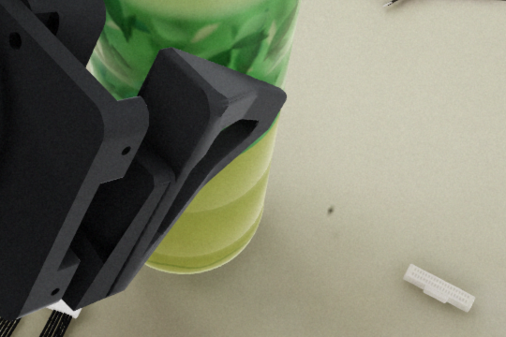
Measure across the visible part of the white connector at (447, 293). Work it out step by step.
Real size ≈ 2.9 cm
Edge pixels: (405, 271), (471, 306)
Size in the image = √((471 − 405)² + (306 − 271)²) = 75 px
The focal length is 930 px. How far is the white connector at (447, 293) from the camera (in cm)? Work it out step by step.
Depth = focal length × real size / size in the image = 930 × 2.9 / 75 = 36.0 cm
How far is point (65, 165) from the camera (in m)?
0.193
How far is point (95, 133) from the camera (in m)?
0.185
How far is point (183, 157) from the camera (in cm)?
21.1
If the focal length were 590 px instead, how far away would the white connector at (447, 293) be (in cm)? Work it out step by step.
Depth = focal length × real size / size in the image = 590 × 2.9 / 75 = 22.8 cm
